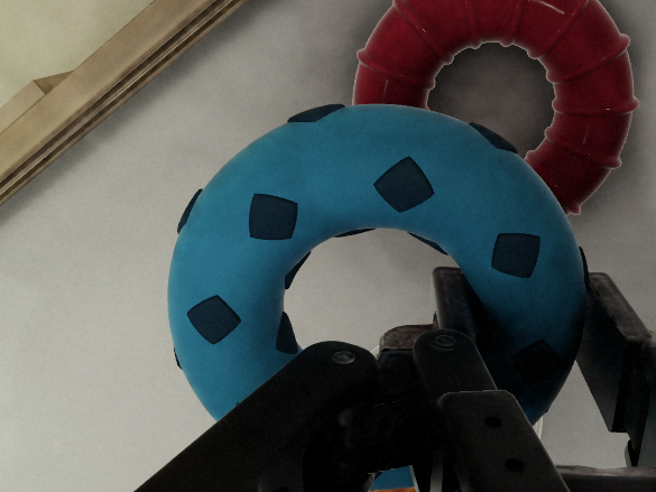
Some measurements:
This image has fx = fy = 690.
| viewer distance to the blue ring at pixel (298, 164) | 13.7 cm |
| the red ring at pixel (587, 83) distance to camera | 21.0 cm |
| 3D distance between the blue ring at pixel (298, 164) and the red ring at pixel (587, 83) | 11.9 cm |
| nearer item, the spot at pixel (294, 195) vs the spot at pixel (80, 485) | The spot at pixel (294, 195) |
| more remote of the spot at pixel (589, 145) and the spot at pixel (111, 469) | The spot at pixel (111, 469) |
